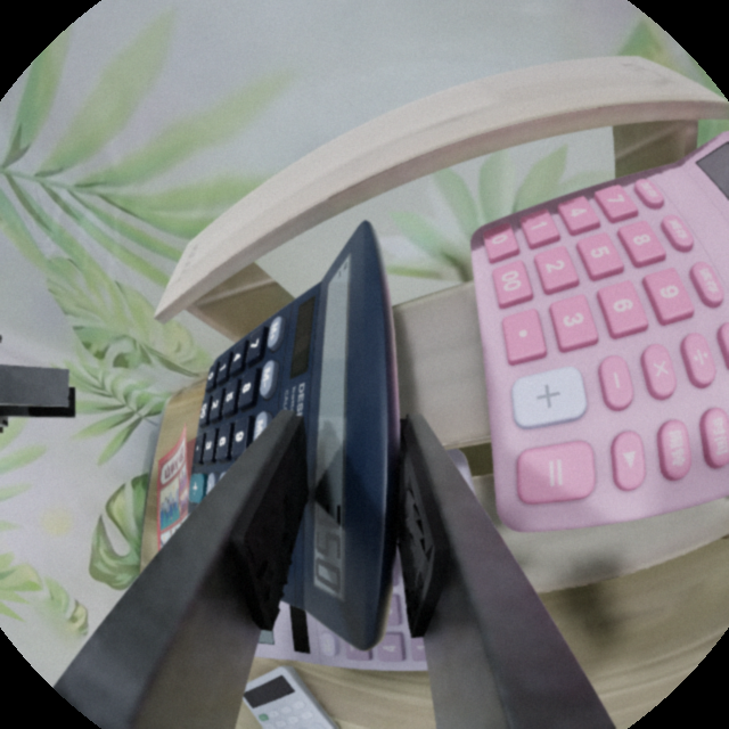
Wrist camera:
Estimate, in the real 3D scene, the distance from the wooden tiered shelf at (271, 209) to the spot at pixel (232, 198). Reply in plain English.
They're about 116 millimetres apart.
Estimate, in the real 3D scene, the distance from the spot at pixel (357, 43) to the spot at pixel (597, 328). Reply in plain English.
They're about 184 millimetres apart.
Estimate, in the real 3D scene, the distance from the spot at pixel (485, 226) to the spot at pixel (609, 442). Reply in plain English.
They're about 98 millimetres apart.
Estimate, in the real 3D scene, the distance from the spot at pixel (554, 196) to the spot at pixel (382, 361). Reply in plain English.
They're about 211 millimetres apart.
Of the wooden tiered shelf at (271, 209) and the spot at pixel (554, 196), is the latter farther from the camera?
Yes
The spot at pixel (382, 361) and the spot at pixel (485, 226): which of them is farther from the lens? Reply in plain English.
The more distant is the spot at pixel (485, 226).
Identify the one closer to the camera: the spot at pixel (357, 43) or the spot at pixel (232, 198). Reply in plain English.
the spot at pixel (357, 43)
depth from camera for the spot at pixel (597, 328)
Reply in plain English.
About 74 millimetres from the camera.
